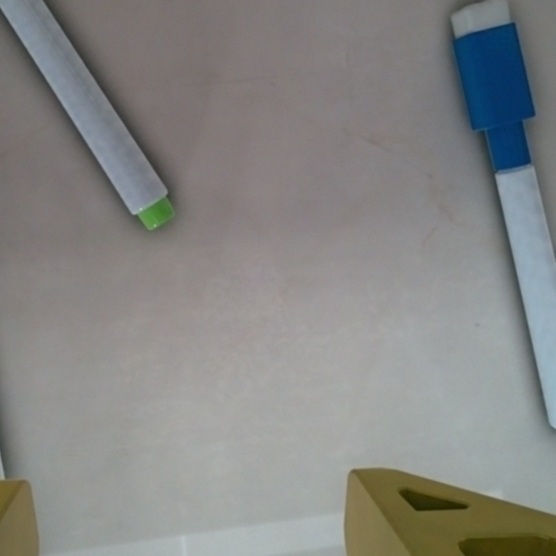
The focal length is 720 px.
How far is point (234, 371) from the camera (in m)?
0.183
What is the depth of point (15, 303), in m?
0.177
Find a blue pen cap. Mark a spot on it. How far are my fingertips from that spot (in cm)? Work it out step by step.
Where the fingertips would meet: at (193, 494), depth ≈ 9.7 cm
Blue pen cap: at (507, 81), depth ≈ 17.7 cm
Forward = object depth − fingertip depth = 17.7 − 9.7 = 8.0 cm
Right of the fingertips ≈ 7.8 cm
Down from the fingertips ≈ -7.0 cm
Total distance = √(forward² + right² + down²) = √(8.0² + 7.8² + (-7.0)²) = 13.2 cm
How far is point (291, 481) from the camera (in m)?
0.185
